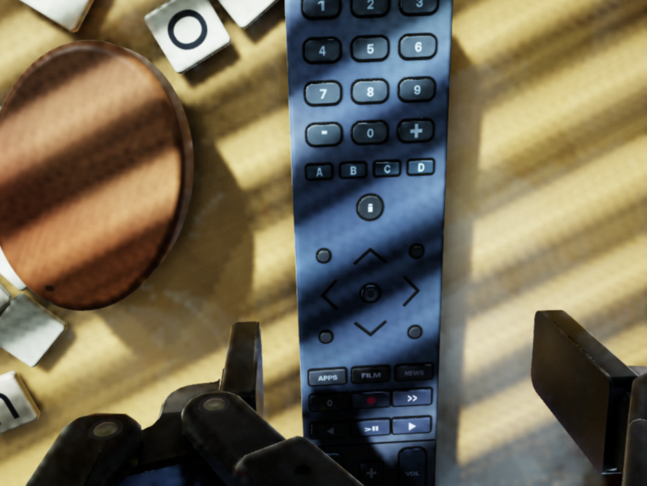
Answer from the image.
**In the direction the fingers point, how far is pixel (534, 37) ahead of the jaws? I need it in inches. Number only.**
1.6

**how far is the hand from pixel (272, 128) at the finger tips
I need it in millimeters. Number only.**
72

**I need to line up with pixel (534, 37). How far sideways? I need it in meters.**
right 0.047

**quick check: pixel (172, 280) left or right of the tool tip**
left

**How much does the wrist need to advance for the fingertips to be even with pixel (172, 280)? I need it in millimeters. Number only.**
41

